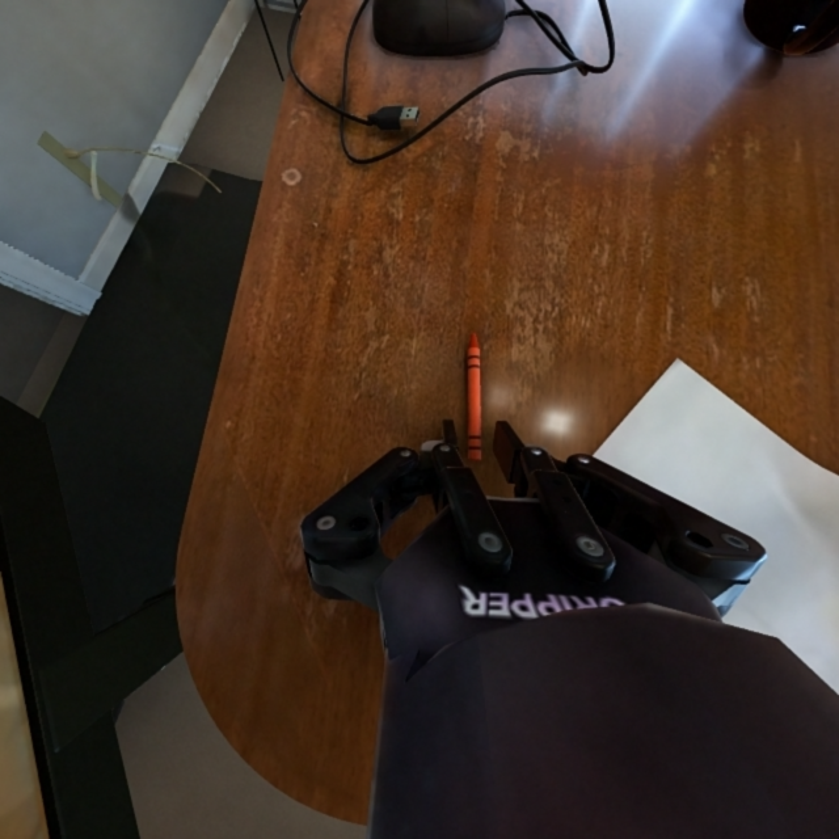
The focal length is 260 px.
tool tip to the black cable at (x=396, y=113), in tool frame
Give it in meters. Answer in a sentence.
Answer:
The three-part move needed to put the fingertips on the black cable at (x=396, y=113) is 0.055 m left, 0.210 m up and 0.117 m forward.
Are the gripper fingertips closer than 0.12 m to pixel (x=425, y=317)?
Answer:
yep
Quick sanity check: is the crayon at (x=473, y=366) closer than 0.07 m to the end effector tips?
Answer:
yep
What is the forward (approach-axis) distance from the jaw tips to pixel (x=546, y=95) (meters)? Answer in a sentence.
Answer:
Only counting the approach direction, pixel (x=546, y=95) is forward of the fingertip plane by 0.149 m.
How distant is pixel (x=139, y=631) from the gripper fingertips (meters)? Answer in a sentence.
Answer:
Right now, pixel (x=139, y=631) is 0.444 m from the gripper tips.
